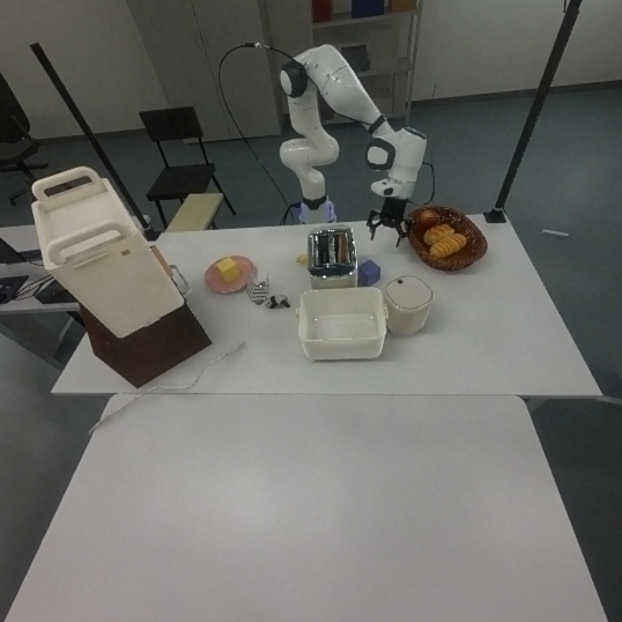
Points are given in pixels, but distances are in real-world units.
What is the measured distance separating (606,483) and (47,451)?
226.6 centimetres

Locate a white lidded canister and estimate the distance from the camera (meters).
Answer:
(404, 301), 0.904 meters

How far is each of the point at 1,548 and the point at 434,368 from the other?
138.7 centimetres

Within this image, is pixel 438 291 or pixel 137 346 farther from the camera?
pixel 438 291

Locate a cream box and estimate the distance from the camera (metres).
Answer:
(95, 238), 0.758 metres

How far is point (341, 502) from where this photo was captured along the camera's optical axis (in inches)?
28.57

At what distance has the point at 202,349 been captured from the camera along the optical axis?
104.8 cm

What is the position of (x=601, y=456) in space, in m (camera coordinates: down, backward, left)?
(0.648, -1.375, -1.285)

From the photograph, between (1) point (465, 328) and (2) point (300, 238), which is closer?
(1) point (465, 328)

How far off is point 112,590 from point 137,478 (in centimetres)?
22.1

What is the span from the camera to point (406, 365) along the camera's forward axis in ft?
3.042

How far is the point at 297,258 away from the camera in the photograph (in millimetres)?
1244

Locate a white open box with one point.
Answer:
[349, 317]

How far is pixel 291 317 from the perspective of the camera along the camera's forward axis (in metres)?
1.091

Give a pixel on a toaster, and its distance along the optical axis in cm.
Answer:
(328,274), 94.5 cm

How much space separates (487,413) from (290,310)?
2.174 feet

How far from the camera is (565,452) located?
139.9 cm

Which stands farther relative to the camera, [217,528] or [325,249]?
[325,249]

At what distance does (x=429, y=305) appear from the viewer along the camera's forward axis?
0.897 metres

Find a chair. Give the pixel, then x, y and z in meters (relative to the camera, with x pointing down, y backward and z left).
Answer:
(168, 189), at (-0.873, -2.324, 1.034)

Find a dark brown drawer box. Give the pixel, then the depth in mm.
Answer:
(180, 334), 953 mm

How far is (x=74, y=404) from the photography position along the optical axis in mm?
1446

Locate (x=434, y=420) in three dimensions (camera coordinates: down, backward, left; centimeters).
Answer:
(29.1, -82.0, -32.4)
